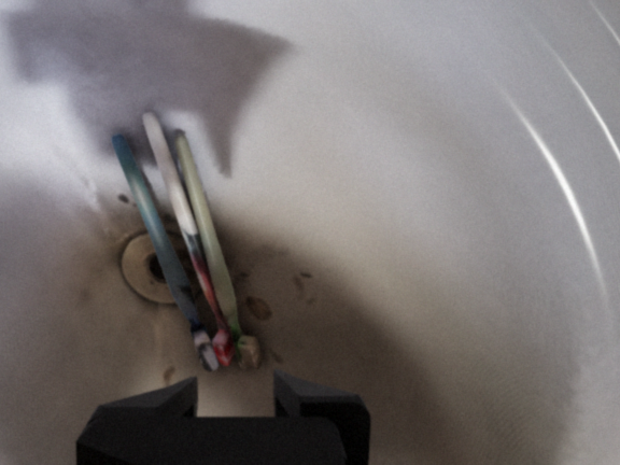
Operator: How far am I from the blue toothbrush at pixel (146, 208), measured at the fingertips? (Unit: millimeters) Format: JSON
Robot: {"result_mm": 122}
Operator: How far am I from the green toothbrush at pixel (222, 279), measured at the fingertips? (Unit: millimeters) Format: JSON
Robot: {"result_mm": 96}
Operator: How far am I from the surface at (264, 337), measured at the fingertips? (Unit: millimeters) Format: JSON
Robot: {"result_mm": 128}
Operator: How far am I from the surface at (336, 277), measured at the fingertips? (Unit: millimeters) Format: JSON
Robot: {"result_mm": 109}
Operator: How far am I from the surface at (83, 25), measured at the fingertips? (Unit: millimeters) Format: JSON
Robot: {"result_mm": 170}
